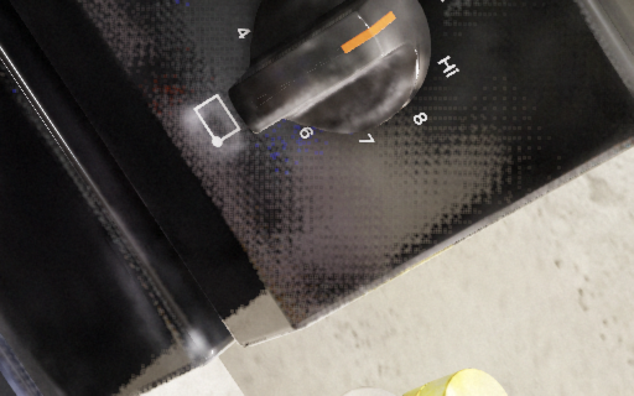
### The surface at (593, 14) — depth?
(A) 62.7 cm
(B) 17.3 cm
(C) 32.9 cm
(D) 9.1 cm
A

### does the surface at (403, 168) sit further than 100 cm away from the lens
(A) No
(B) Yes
A

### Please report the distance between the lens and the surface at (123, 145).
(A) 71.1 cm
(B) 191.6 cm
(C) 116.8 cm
A

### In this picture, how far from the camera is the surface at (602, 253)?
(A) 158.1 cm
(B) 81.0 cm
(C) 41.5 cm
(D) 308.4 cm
B

